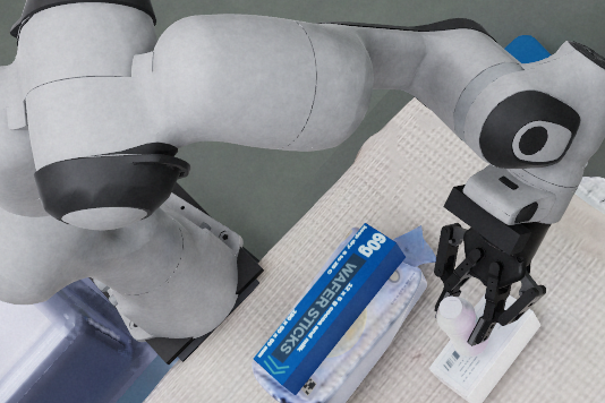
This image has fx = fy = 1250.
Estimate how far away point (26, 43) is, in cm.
101.3
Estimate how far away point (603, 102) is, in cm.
124.5
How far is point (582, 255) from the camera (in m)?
1.538
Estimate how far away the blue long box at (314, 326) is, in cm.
143.0
